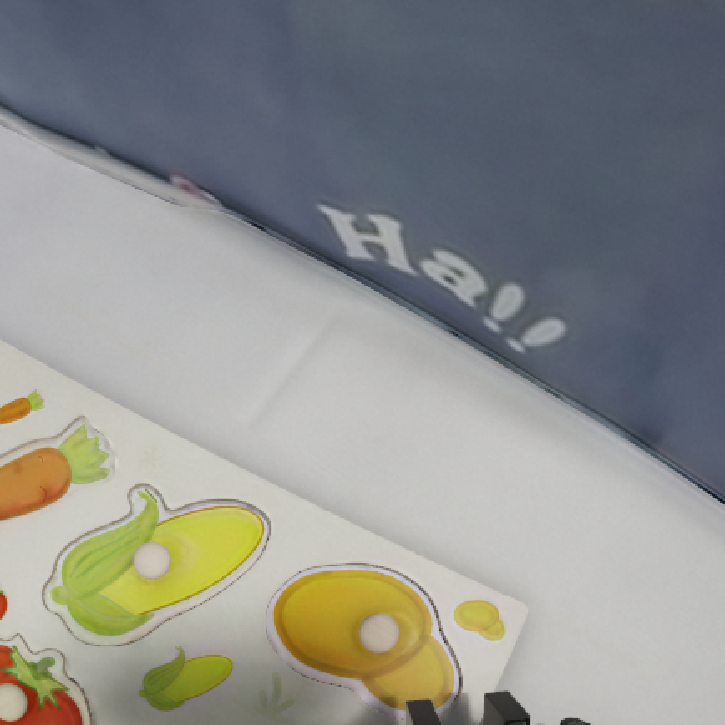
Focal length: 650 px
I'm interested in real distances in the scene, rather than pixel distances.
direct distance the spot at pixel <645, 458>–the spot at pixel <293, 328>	16 cm.
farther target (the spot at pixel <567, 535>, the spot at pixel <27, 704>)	The spot at pixel <567, 535>.
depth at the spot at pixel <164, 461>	23 cm.
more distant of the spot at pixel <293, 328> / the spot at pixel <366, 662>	The spot at pixel <293, 328>.
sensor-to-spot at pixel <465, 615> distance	21 cm.
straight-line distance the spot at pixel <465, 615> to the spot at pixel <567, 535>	5 cm.
